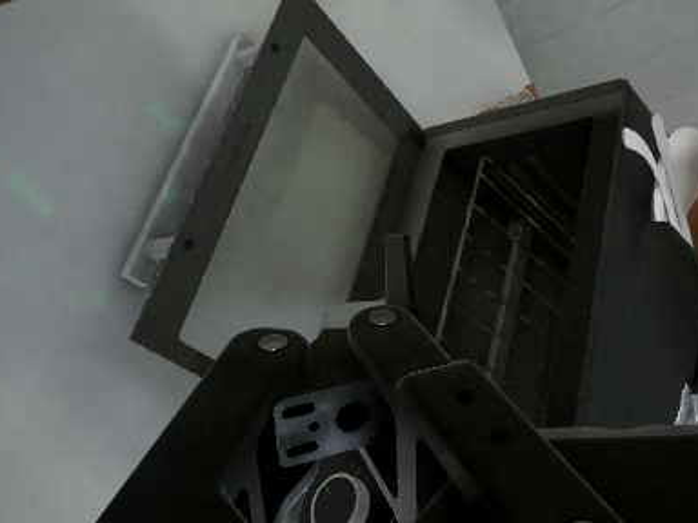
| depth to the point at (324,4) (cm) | 59.1 |
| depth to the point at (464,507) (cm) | 8.6 |
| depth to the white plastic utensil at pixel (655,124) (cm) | 45.3 |
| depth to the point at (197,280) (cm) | 41.8 |
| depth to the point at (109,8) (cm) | 46.4 |
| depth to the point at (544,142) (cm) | 54.2 |
